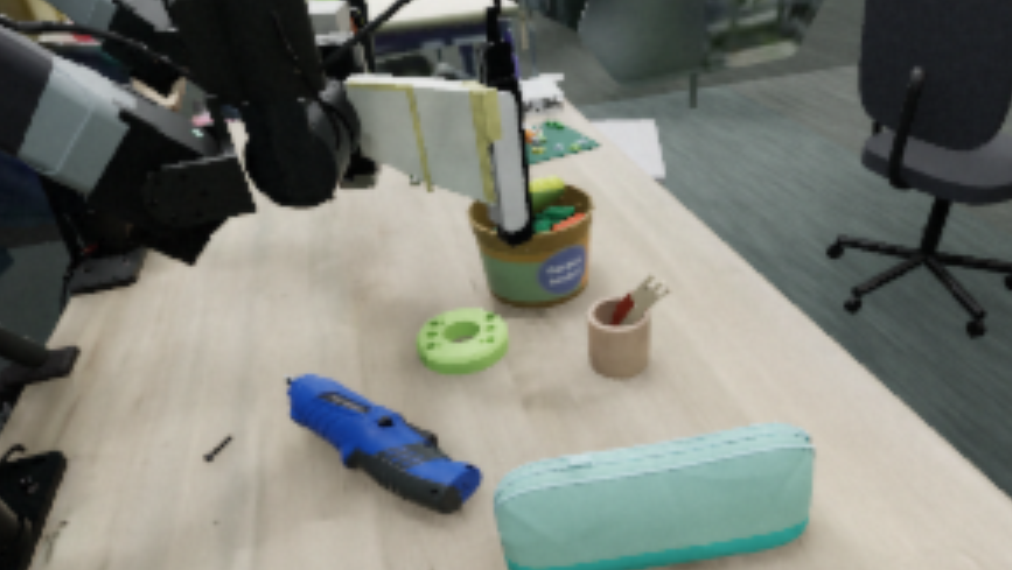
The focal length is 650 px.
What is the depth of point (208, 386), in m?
0.625
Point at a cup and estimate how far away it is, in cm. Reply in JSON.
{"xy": [625, 354], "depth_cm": 58.9}
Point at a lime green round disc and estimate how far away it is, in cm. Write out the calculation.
Location: (439, 337)
Edge pixels: (417, 340), (507, 340)
Size in the image = 507 - 417 = 90 px
Actual size: about 8.9 cm
Distance from the camera = focal length * actual size / size in the image = 650 * 8.9 / 90 = 64.3 cm
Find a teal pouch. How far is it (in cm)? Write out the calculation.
Location: (569, 494)
Edge pixels: (497, 531), (811, 478)
Size in the image = sqrt((811 - 497)^2 + (531 - 478)^2) = 318 px
Actual size: about 20.9 cm
Distance from the camera = focal length * actual size / size in the image = 650 * 20.9 / 318 = 42.7 cm
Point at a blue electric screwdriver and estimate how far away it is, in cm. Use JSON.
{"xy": [355, 438], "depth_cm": 50.9}
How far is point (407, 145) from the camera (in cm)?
48.4
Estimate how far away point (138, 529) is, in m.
0.493
